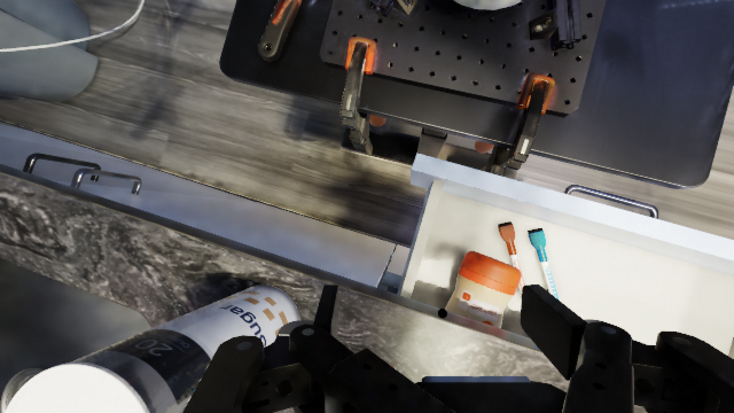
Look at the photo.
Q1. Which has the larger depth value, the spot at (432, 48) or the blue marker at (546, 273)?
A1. That would be the blue marker at (546, 273).

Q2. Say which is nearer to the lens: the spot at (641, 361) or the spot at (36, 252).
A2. Closer: the spot at (641, 361)

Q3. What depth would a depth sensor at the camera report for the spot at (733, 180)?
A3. Looks like 1034 millimetres.

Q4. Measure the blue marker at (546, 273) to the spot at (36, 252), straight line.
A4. Around 613 millimetres, point to point.

